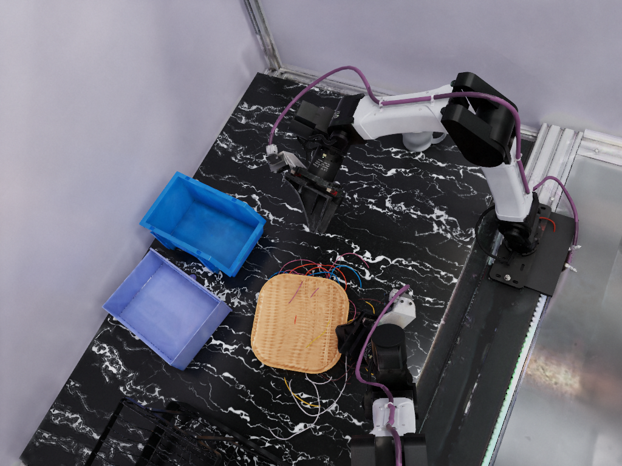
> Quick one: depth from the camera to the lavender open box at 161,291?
127.1 centimetres.
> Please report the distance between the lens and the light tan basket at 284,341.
116.1 centimetres.
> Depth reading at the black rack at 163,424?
109.9 centimetres.
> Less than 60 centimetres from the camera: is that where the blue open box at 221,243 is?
No.
